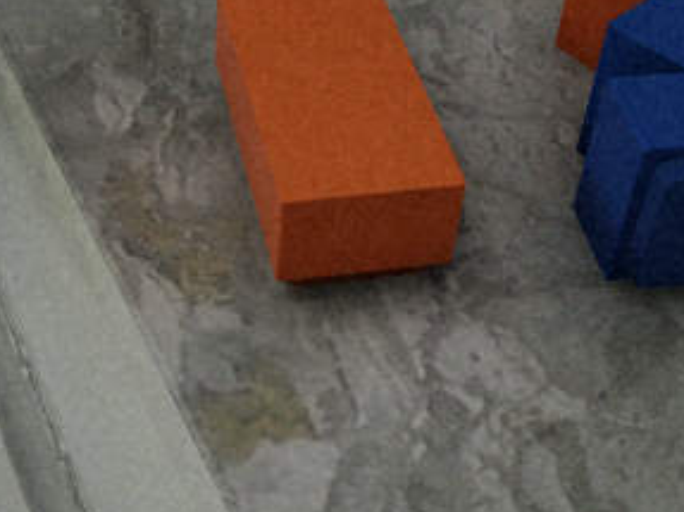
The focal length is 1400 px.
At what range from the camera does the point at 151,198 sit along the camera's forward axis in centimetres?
26.3

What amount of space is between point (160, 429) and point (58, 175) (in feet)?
0.189

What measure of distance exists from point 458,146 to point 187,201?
56 millimetres

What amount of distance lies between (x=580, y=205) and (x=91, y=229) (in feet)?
0.298

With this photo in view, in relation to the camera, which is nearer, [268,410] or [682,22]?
[268,410]

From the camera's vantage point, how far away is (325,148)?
0.787 feet

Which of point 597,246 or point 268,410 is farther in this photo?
point 597,246

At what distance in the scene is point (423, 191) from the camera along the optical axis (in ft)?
0.773

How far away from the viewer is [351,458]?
0.739ft

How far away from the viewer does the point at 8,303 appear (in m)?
0.267

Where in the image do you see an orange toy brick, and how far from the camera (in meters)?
(344,139), 0.242 meters

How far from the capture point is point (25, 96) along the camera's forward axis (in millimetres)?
282

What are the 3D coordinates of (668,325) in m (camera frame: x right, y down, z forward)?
(0.057, 0.012, 0.252)

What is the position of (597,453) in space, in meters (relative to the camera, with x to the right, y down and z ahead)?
(0.040, 0.031, 0.230)

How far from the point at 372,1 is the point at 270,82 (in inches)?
1.30

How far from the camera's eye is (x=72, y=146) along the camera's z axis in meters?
0.272

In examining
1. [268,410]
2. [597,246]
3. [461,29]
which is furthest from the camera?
[461,29]

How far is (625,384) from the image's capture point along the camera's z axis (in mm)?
241
